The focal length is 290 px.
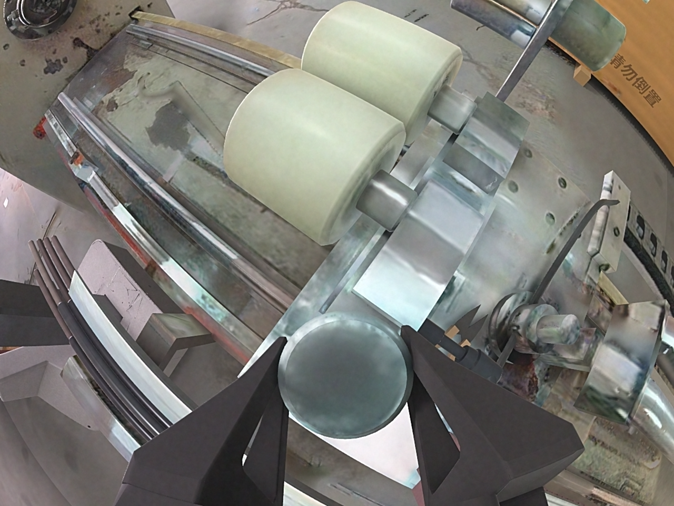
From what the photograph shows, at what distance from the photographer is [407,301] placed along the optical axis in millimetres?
115

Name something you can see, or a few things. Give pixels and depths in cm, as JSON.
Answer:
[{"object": "dark rod", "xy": [91, 353], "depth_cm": 22.4}, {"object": "long tray", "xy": [170, 328], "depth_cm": 26.8}, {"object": "weathered rail", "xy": [166, 270], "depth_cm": 34.4}, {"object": "metal roller carriage", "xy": [400, 249], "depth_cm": 12.0}, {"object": "metal guide rail", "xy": [168, 200], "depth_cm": 32.3}]

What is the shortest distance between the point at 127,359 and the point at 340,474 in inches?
40.84

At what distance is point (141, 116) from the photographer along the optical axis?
0.41 m

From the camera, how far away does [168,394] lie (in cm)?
18.0

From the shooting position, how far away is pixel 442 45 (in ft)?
0.37

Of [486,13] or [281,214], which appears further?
[486,13]

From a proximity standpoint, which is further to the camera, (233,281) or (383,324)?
(233,281)

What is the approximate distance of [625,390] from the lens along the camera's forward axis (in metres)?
0.12

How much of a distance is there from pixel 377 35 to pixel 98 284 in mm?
1106

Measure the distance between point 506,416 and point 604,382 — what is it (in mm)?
205

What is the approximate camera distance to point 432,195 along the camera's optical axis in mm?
124

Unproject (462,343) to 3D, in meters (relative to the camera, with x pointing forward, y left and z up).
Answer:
(0.239, -0.113, -0.081)

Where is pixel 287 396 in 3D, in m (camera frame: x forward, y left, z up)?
(0.085, 0.016, -0.046)

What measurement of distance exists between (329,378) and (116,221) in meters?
0.47

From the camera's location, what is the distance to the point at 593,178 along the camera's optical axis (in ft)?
3.68

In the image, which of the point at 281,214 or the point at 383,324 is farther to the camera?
the point at 281,214

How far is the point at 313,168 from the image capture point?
10.3cm
